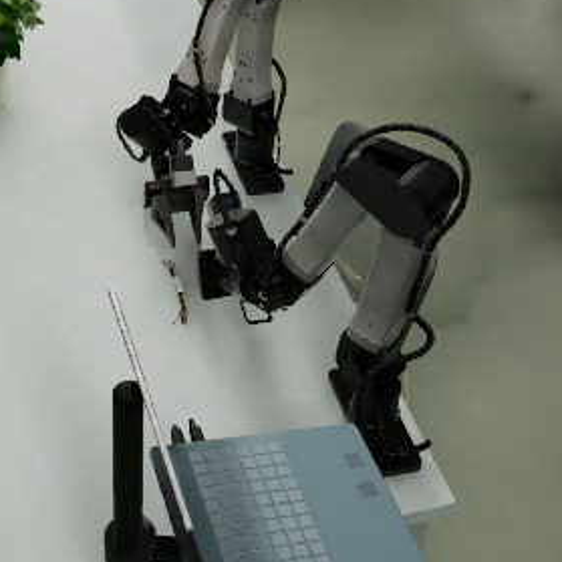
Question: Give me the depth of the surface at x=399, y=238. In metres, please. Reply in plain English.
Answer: 1.4m from the camera.

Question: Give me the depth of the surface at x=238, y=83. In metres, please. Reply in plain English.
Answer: 2.0m from the camera.

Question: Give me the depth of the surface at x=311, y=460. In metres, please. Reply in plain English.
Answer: 1.4m from the camera.

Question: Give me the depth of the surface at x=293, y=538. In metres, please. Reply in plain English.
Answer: 1.3m from the camera.

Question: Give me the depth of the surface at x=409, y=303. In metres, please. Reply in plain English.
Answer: 1.5m from the camera.

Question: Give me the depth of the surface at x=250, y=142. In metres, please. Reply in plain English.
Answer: 2.1m from the camera.

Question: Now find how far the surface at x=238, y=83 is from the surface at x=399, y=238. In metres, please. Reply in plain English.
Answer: Somewhere around 0.7m.

